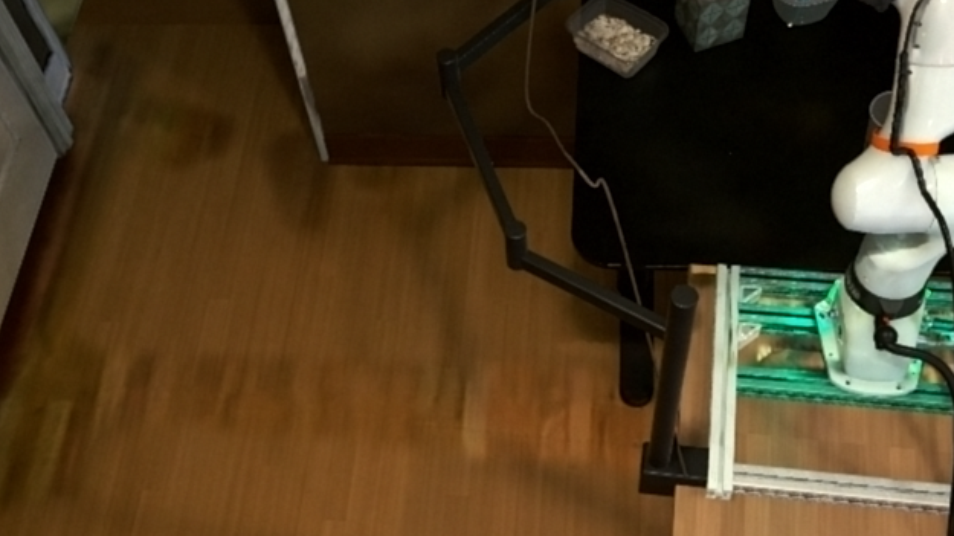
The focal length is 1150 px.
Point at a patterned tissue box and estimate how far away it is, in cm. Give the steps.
Pixel: (721, 17)
Endpoints: (675, 19), (746, 15)
Size in the image = sqrt((746 - 675)**2 + (19 - 15)**2) = 71 px
Real size ~ 15.2 cm
Distance = focal length * real size / size in the image = 1150 * 15.2 / 71 = 246.2 cm
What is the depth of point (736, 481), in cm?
182.5
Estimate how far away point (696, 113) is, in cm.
232.8
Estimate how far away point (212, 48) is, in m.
3.527
